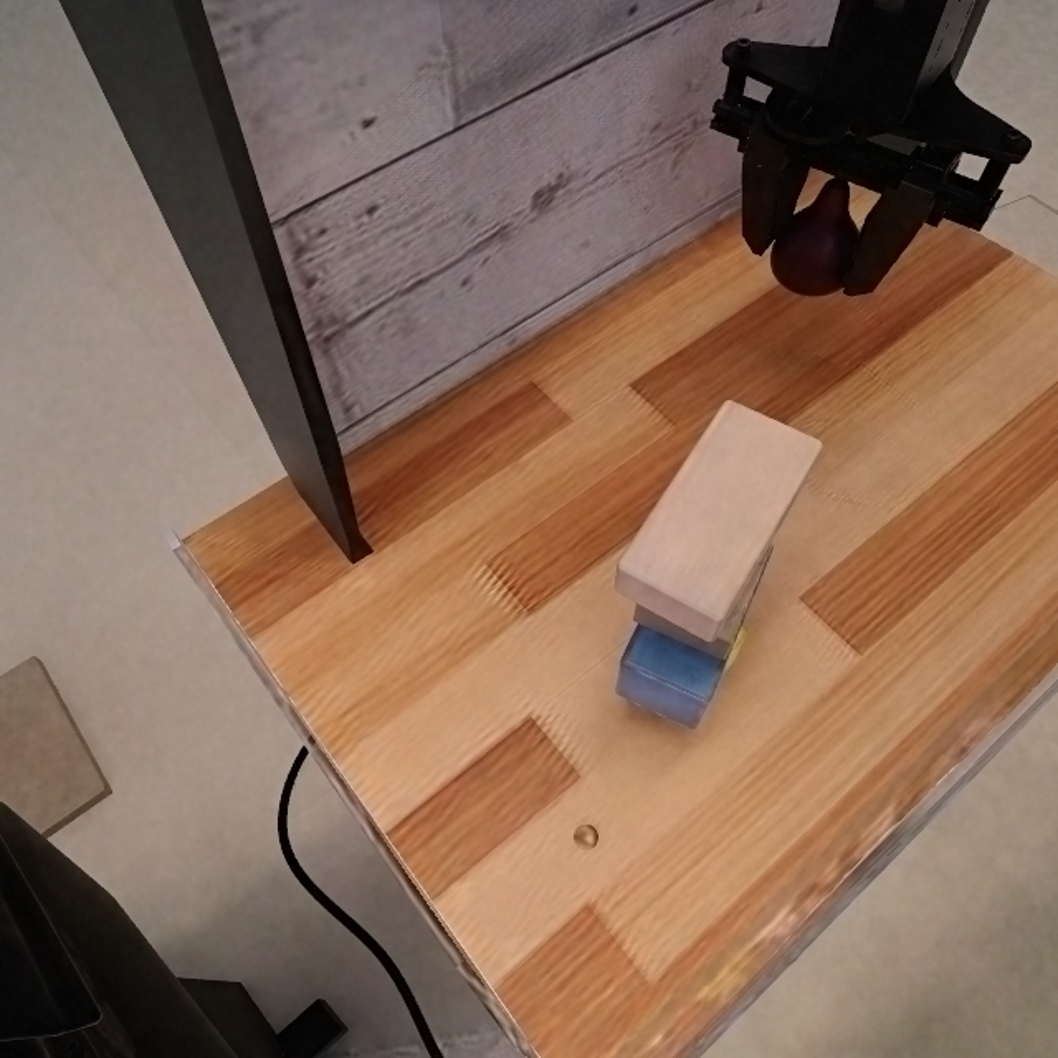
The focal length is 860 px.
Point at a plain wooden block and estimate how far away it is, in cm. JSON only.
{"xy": [743, 455], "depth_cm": 22.6}
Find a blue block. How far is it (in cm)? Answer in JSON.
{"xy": [683, 676], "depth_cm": 25.8}
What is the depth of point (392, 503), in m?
0.36
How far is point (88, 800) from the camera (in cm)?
83.0
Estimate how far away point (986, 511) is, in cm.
35.2
